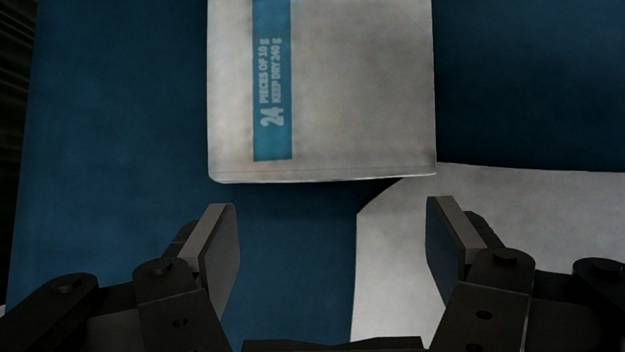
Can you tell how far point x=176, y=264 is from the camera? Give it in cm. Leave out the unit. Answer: 11.2
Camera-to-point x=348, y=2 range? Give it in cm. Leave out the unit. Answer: 21.6
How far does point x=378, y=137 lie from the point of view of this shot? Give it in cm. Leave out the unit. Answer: 21.2
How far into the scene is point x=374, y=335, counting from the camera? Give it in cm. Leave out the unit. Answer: 24.0
